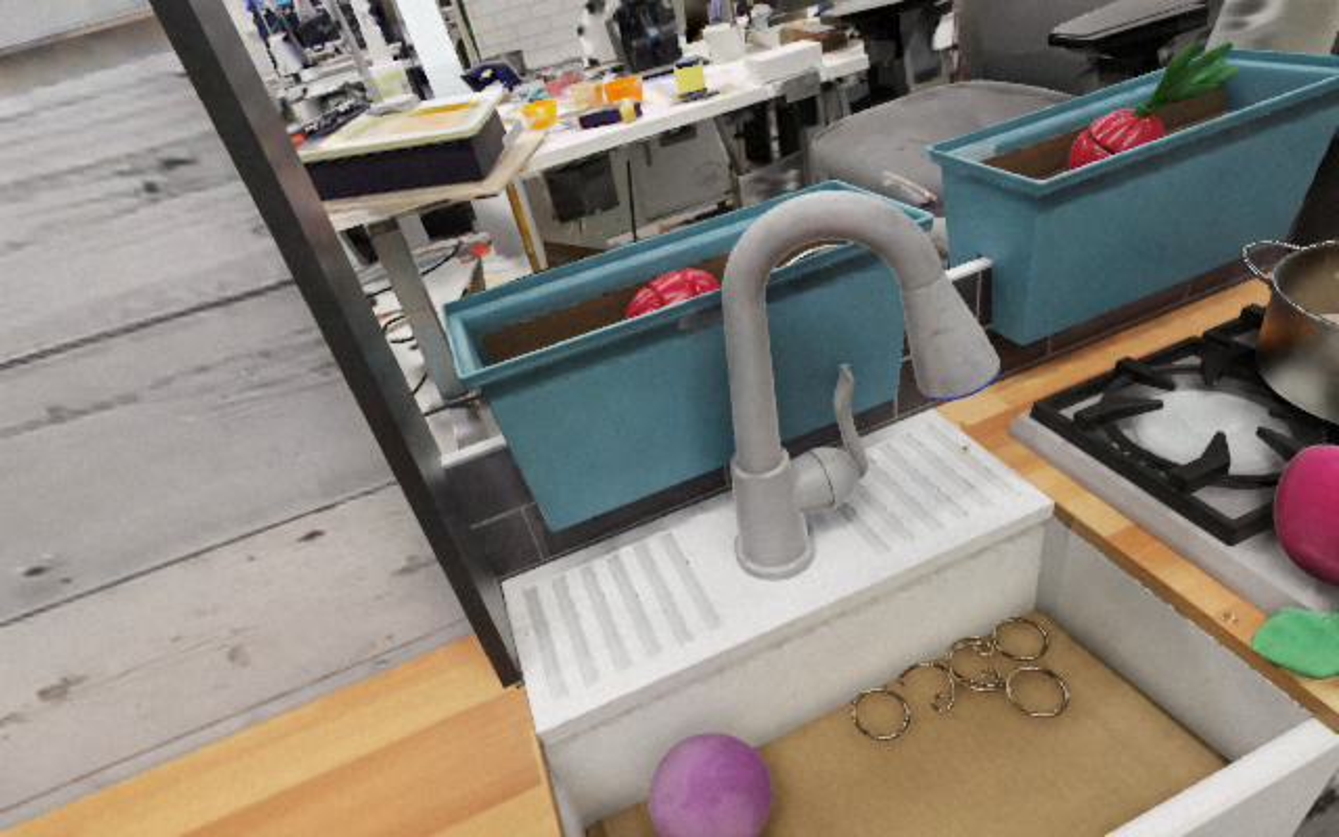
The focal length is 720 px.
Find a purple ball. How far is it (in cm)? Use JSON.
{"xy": [718, 802], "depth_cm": 37.5}
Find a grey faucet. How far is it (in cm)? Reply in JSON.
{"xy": [760, 551], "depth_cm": 41.7}
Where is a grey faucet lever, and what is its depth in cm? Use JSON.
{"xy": [840, 461], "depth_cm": 41.0}
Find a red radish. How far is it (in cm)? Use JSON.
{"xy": [1204, 70], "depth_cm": 43.0}
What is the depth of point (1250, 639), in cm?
34.1
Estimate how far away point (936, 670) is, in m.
0.47
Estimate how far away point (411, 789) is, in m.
0.36
